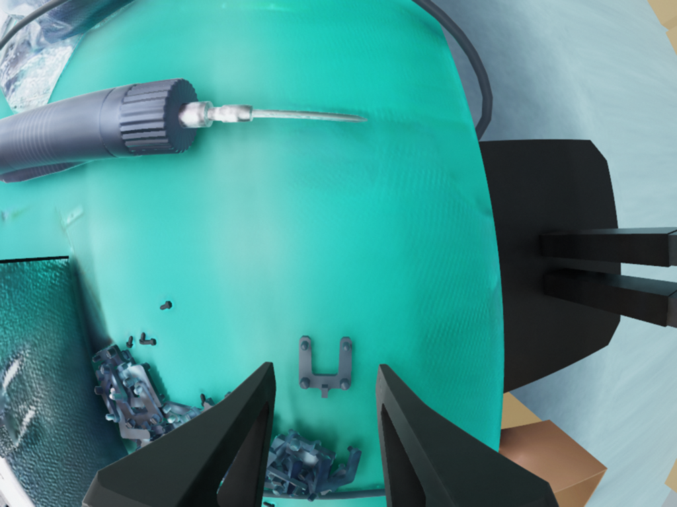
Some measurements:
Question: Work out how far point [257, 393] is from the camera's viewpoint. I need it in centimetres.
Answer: 8.0 centimetres.

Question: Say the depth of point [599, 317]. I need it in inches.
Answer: 23.8 inches.

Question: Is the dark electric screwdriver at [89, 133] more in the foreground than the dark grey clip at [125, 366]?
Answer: Yep.

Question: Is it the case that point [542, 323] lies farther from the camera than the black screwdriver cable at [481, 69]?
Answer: Yep.

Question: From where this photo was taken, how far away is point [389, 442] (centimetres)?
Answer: 8.4 centimetres.

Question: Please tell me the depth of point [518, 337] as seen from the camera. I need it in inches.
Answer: 23.7 inches.

